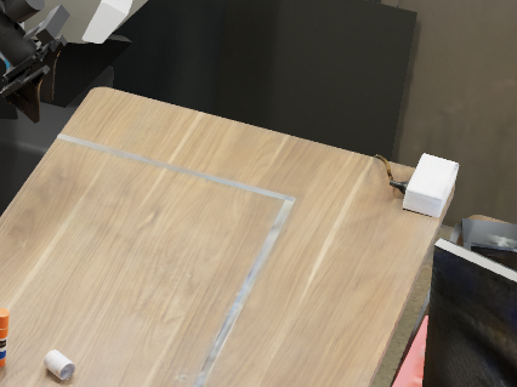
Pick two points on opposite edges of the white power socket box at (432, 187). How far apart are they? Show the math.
Actual size ~ 7.7 cm
Endpoints: (411, 178), (449, 194)
Size in the image = sqrt((449 - 411)**2 + (194 - 178)**2) = 41 px
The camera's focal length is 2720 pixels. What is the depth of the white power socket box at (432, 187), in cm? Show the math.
Distance = focal length * actual size / size in the image = 2720 * 7.7 / 41 = 510.8 cm
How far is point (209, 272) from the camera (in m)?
4.804
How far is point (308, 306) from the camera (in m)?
4.755
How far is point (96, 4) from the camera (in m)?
6.132
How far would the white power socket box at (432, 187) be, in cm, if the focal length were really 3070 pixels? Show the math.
Distance = focal length * actual size / size in the image = 3070 * 7.7 / 41 = 576.6 cm
